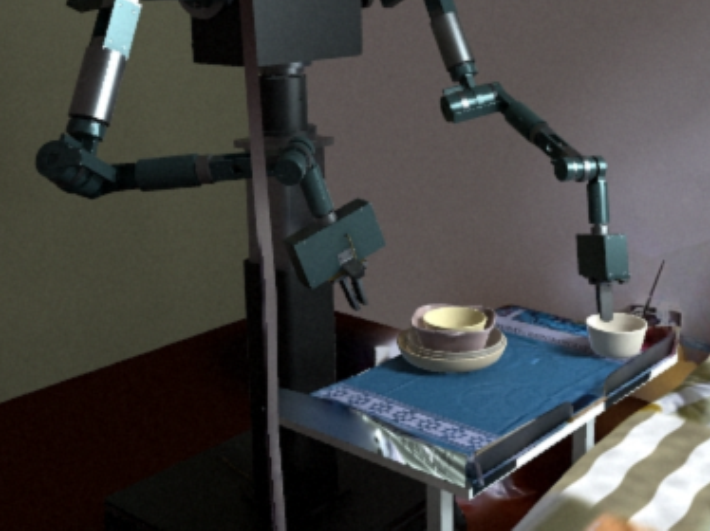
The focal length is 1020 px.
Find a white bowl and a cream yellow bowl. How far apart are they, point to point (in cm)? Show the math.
White bowl: pixel (623, 344), depth ~ 186.7 cm
Cream yellow bowl: pixel (469, 323), depth ~ 193.1 cm
Gap in the image plane ~ 28.0 cm
Depth gap = 193.1 - 186.7 = 6.4 cm
Distance = sqrt(gap in the image plane**2 + depth gap**2) = sqrt(28.0**2 + 6.4**2) = 28.7 cm
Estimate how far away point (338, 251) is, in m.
1.656
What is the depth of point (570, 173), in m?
1.917
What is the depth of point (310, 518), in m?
2.136
